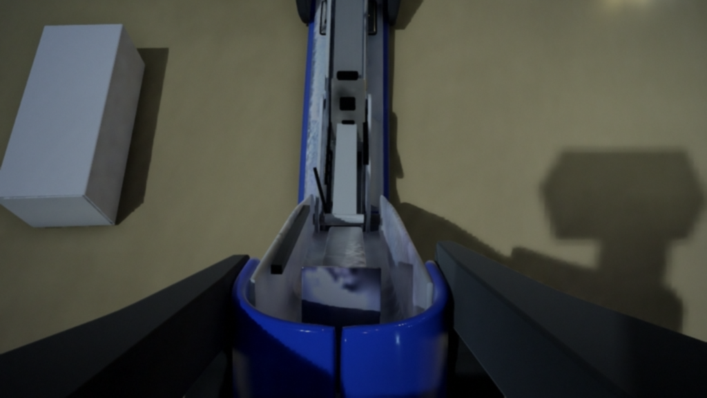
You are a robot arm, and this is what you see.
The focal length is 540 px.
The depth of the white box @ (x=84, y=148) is 18.5cm.
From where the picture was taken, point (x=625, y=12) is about 24.4cm away.
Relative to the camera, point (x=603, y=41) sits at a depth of 23.7cm.
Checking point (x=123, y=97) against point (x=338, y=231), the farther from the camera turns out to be point (x=123, y=97).
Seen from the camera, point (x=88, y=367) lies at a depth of 4.2cm.
